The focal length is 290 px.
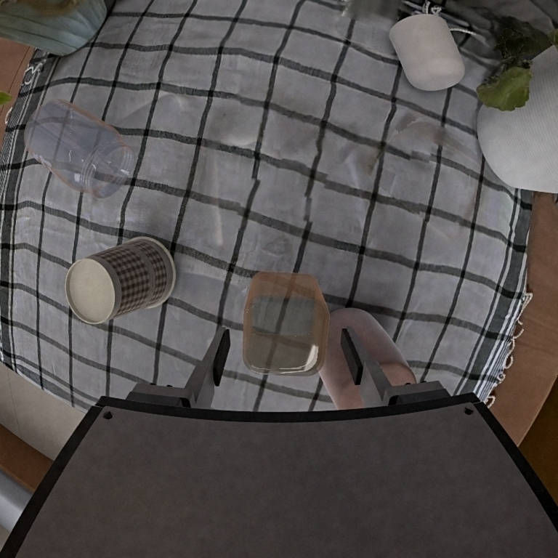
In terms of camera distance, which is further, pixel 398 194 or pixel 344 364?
pixel 398 194

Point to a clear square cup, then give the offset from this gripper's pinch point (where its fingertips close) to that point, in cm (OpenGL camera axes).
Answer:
(275, 297), offset (-0.7, 2.6, 0.3)

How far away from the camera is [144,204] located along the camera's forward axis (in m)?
0.261

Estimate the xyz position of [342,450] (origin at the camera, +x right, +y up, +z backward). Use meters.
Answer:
(0.019, -0.052, -0.075)

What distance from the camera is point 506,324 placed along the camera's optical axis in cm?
27.7

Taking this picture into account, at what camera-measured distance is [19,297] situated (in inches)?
10.99

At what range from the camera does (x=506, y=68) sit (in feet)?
0.422

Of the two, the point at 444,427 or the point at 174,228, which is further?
the point at 174,228

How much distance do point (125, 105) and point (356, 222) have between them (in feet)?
0.913

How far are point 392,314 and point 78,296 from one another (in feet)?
0.943

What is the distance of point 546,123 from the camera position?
0.132 metres

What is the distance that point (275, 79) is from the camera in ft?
0.790

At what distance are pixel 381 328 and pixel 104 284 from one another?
0.222m

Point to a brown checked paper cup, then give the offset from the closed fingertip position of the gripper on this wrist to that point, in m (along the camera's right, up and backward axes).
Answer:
(107, 296), offset (-0.129, 0.026, 0.004)

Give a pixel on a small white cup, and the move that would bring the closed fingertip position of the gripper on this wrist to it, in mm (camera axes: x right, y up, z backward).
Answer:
(429, 49), offset (133, 248, 8)

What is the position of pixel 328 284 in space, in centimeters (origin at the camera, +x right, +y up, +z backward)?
(4.8, -0.5, -27.4)

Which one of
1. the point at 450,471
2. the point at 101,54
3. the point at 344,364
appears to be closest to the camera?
the point at 450,471

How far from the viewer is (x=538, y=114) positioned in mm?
138

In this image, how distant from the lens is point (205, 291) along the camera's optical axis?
275mm

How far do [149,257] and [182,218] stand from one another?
54 millimetres
